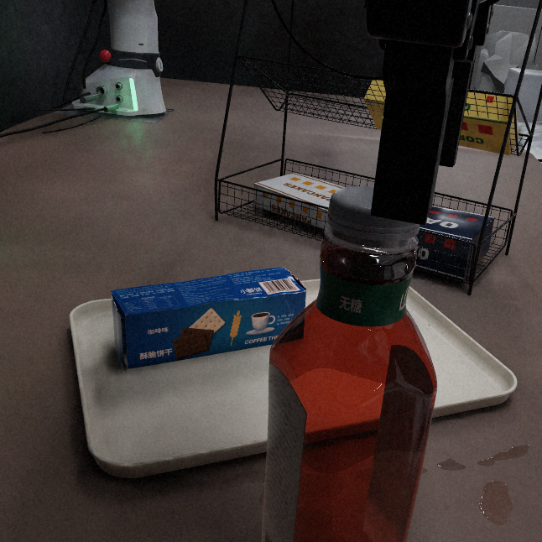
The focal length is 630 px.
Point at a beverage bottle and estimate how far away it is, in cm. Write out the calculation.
Pixel: (350, 521)
Endpoints: (267, 422), (429, 429)
Size in the image = sqrt((429 - 267)**2 + (429 - 422)**2) = 162 px
Actual size ~ 8.0 cm
Distance = focal length * actual size / size in the image = 630 * 8.0 / 162 = 31.1 cm
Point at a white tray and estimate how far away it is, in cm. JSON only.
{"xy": [131, 407], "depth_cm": 51.4}
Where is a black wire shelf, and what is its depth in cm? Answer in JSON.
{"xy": [239, 58], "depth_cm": 87.8}
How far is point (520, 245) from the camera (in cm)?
97.7
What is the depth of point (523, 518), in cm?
44.9
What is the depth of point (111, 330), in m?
0.620
